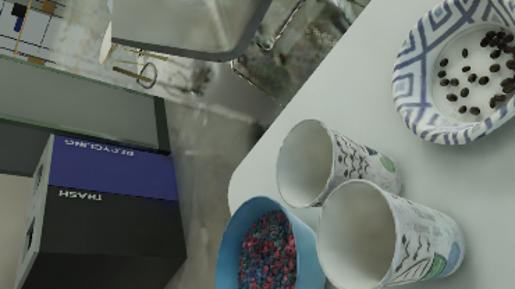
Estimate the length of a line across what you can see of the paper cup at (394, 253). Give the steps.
Actual size ≈ 12.2 cm
Edge pixels: (317, 219), (446, 276)
Apparent size = √((446 − 317)² + (276 − 219)²) = 141 px
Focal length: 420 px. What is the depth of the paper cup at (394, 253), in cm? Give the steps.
Distance from the camera = focal length × actual size / apparent size = 420 × 12.2 / 141 = 36.3 cm
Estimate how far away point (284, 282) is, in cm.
49.3
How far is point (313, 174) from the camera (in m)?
0.456
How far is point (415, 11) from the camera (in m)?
0.492
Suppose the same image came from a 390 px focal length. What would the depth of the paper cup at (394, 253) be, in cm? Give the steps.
Distance from the camera = focal length × actual size / apparent size = 390 × 12.2 / 141 = 33.7 cm
